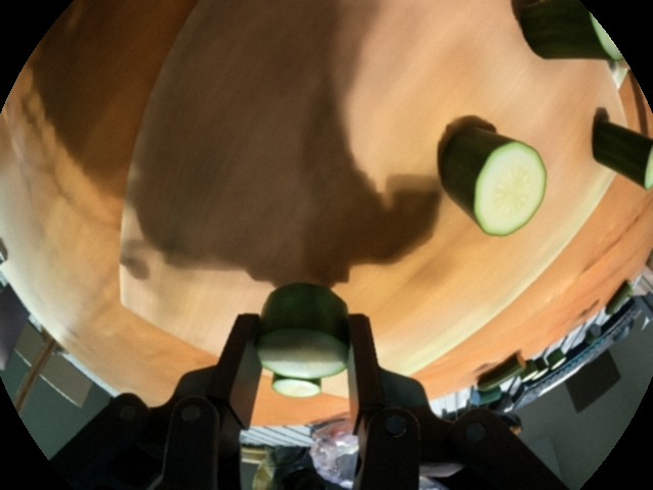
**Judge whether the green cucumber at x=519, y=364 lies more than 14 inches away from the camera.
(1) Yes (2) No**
(2) No

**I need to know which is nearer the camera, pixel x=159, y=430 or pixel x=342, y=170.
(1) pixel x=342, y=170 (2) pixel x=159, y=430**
(2) pixel x=159, y=430

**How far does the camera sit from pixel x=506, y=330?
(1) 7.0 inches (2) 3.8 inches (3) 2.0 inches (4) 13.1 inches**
(1) 7.0 inches

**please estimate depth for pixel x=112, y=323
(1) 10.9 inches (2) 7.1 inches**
(2) 7.1 inches

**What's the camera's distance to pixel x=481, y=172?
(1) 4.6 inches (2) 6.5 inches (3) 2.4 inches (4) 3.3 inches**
(3) 2.4 inches

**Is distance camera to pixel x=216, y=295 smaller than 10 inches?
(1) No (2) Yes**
(2) Yes

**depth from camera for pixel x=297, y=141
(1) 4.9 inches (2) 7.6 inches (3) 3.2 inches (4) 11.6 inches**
(3) 3.2 inches

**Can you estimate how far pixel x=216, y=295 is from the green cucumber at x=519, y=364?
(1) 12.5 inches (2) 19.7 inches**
(1) 12.5 inches

